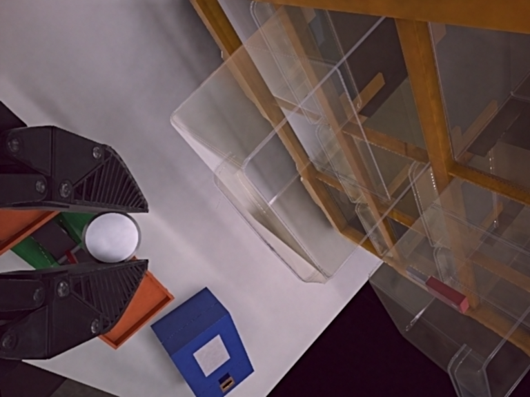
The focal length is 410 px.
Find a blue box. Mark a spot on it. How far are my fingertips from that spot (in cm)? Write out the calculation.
Where the fingertips would meet: at (124, 236), depth ≈ 19.4 cm
Blue box: at (217, 346), depth ≈ 46.2 cm
Ahead = object depth − fingertip depth = 46.2 − 19.4 = 26.8 cm
Right of the fingertips ≈ 1.4 cm
Down from the fingertips ≈ 14.9 cm
Distance = √(ahead² + right² + down²) = √(26.8² + 1.4² + 14.9²) = 30.7 cm
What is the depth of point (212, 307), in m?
0.460
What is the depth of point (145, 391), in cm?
50.0
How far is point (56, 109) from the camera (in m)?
0.309
